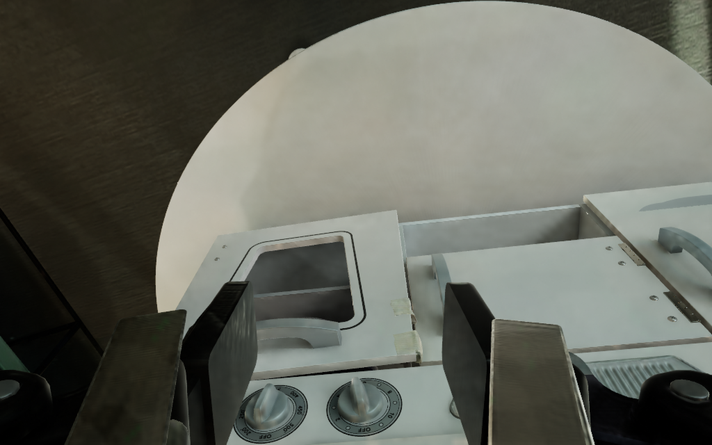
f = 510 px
Query: Could you estimate how far the point at (9, 227) is from the camera? Tell me briefly.
Result: The scene depth at the point at (9, 227) is 161.7 cm.
Query: What is the direct line distance between the point at (460, 429) and the point at (612, 227)? Use a full sentence.
Result: The actual distance between the point at (460, 429) and the point at (612, 227) is close to 35.4 cm.
Query: Which is further off, the point at (460, 429) or the point at (545, 376)? Use a full sentence.
Result: Measured from the camera, the farther of the point at (460, 429) and the point at (545, 376) is the point at (460, 429).
Query: Please identify which of the point at (637, 195) and the point at (377, 274) is nearest the camera. Use a full sentence.
Result: In this photo, of the point at (637, 195) and the point at (377, 274), the one closer to the camera is the point at (377, 274).
Query: How far off is the point at (386, 216) from whoever took this picture? Use a full sentence.
Result: The picture puts the point at (386, 216) at a depth of 67.5 cm.
Query: distance from camera to the point at (612, 227)? Use a full sentence.
Result: The point at (612, 227) appears at a camera distance of 59.5 cm.
Query: distance between the point at (9, 227) and the point at (377, 274)? Use a full sentence.
Result: The actual distance between the point at (9, 227) and the point at (377, 274) is close to 155.2 cm.
